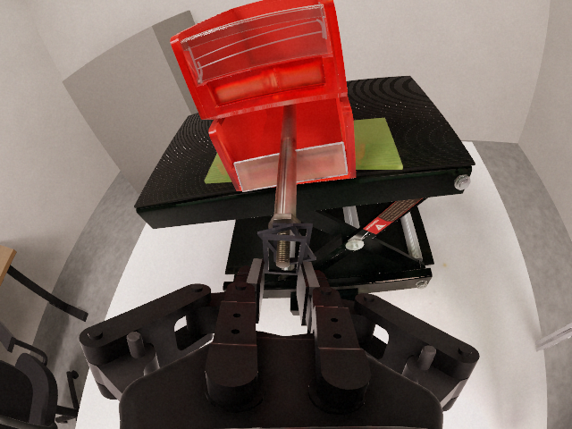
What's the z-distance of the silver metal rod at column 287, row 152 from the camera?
I'd estimate 183 mm.

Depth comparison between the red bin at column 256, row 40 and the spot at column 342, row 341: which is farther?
It would be the red bin at column 256, row 40.

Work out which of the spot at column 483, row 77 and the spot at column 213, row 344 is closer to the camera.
The spot at column 213, row 344 is closest.

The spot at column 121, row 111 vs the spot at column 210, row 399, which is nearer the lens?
The spot at column 210, row 399 sits closer.

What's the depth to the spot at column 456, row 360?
The depth is 61 mm.

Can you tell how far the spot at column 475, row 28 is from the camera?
I'd estimate 1013 mm.

